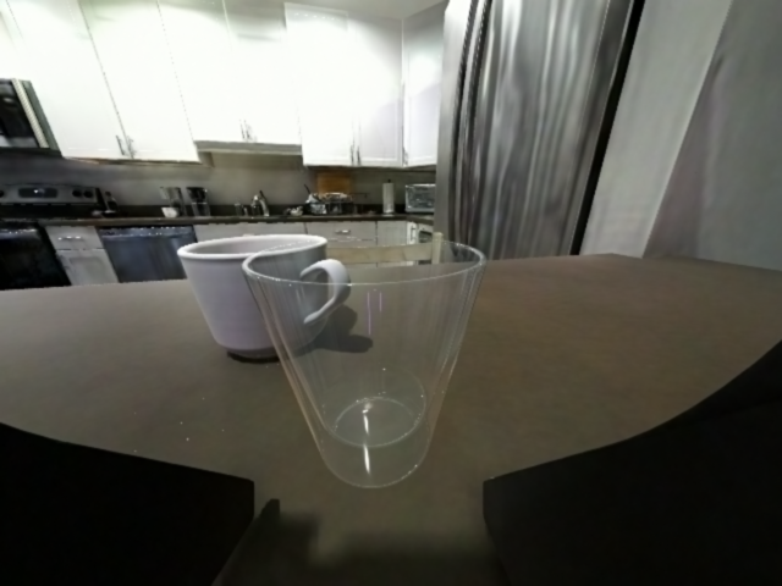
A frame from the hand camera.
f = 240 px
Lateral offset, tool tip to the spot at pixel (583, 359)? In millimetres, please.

That's 136 millimetres to the right.

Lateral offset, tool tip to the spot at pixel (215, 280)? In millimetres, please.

That's 89 millimetres to the left.

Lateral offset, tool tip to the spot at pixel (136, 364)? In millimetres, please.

That's 162 millimetres to the left.

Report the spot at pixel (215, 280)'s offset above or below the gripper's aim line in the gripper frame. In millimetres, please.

It's 72 millimetres up.

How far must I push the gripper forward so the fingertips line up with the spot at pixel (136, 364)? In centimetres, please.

8.4 centimetres ahead.

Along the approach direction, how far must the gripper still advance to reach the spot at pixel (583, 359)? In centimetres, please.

The spot at pixel (583, 359) is 8.5 centimetres ahead.

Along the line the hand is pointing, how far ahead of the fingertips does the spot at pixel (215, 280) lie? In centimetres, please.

Approx. 5.5 centimetres.

